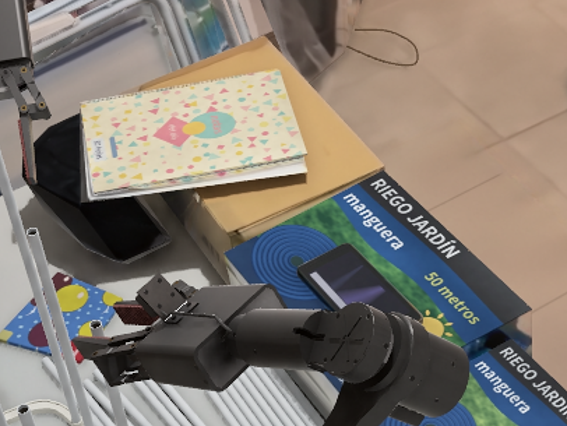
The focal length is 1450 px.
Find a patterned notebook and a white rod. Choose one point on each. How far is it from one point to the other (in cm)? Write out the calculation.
Patterned notebook: pixel (261, 118), depth ≈ 204.6 cm
White rod: pixel (63, 380), depth ≈ 179.1 cm
Offset across the image ≈ 40.8 cm
Depth offset = 204.6 - 179.1 = 25.5 cm
Straight-line distance = sqrt(offset across the image^2 + depth offset^2) = sqrt(40.8^2 + 25.5^2) = 48.1 cm
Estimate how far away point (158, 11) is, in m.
2.948
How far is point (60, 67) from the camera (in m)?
2.803
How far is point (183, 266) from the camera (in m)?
2.065
